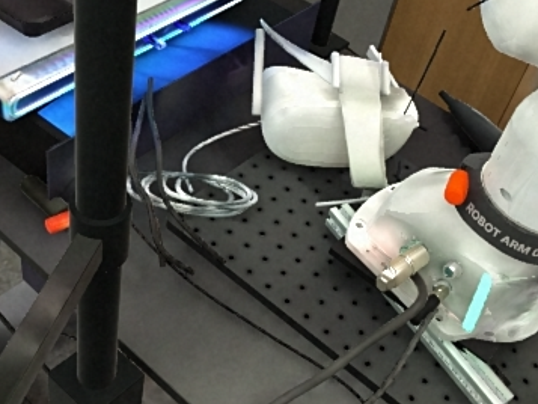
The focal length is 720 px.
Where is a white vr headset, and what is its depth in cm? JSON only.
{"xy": [312, 128], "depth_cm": 82.9}
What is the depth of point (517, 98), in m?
1.922
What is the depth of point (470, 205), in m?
0.657
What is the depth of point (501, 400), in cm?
67.1
